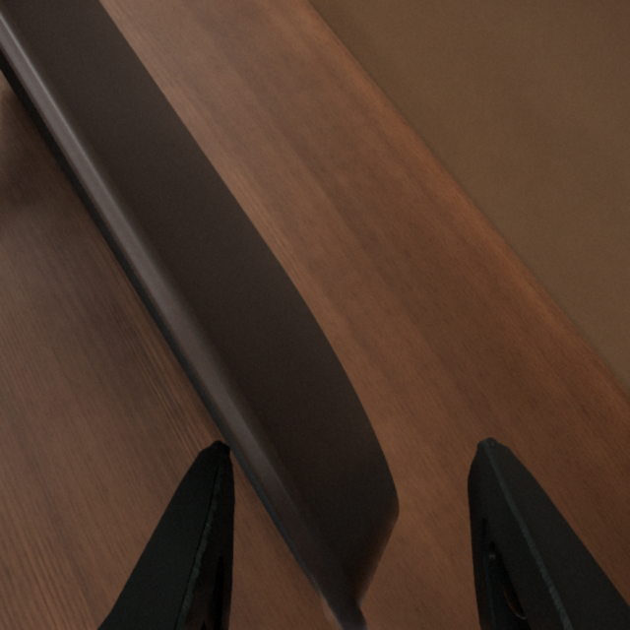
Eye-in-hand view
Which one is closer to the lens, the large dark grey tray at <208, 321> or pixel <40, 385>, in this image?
The large dark grey tray at <208, 321>.
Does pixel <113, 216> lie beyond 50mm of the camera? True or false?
True.
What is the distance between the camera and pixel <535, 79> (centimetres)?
Approx. 39.2cm.
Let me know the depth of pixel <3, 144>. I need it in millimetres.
Approx. 437mm.
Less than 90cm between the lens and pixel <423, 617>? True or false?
True.
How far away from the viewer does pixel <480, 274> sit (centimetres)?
Approx. 45.3cm.
